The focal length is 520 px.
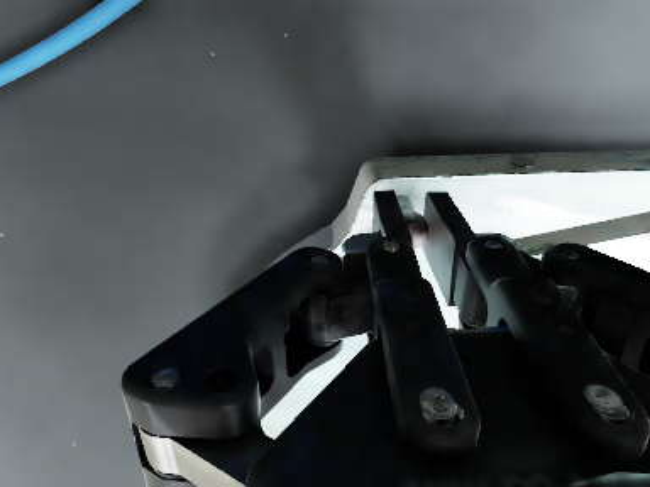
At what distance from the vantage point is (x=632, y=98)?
7.83 inches

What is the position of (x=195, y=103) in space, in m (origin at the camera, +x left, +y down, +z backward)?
(0.049, -0.053, -0.196)

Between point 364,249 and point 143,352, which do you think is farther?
point 143,352

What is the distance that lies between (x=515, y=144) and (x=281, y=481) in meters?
0.173

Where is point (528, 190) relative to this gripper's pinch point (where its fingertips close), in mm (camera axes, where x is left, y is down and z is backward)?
(-46, -11, -11)

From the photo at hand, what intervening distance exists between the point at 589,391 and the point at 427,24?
0.483ft

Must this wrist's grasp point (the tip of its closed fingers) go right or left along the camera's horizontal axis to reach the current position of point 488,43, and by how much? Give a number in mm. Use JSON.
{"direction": "right", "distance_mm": 31}

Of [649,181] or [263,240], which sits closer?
[649,181]

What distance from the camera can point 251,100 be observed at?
0.644 feet

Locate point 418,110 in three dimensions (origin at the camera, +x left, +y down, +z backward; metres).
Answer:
(-0.036, -0.051, -0.199)

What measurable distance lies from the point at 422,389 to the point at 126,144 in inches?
6.52

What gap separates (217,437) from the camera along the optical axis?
0.086 metres

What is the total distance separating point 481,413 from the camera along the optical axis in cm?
8.3

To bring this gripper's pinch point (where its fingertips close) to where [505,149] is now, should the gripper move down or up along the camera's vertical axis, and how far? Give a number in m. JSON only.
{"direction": "up", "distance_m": 0.030}

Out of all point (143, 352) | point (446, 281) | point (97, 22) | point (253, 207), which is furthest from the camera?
point (143, 352)

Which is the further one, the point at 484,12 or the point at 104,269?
the point at 104,269

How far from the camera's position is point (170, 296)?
0.237m

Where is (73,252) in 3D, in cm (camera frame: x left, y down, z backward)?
(10.8, 0.4, -22.5)

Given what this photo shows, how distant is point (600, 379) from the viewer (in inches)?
3.20

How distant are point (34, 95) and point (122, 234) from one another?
62 millimetres

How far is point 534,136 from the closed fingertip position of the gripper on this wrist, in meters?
0.072

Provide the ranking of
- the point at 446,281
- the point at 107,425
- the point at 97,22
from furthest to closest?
1. the point at 107,425
2. the point at 97,22
3. the point at 446,281

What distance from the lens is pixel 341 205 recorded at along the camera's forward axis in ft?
0.713

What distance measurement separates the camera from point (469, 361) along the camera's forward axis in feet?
0.310

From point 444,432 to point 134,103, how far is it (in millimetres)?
171

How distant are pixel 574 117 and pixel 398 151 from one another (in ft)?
0.231

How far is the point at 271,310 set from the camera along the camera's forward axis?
0.350 ft
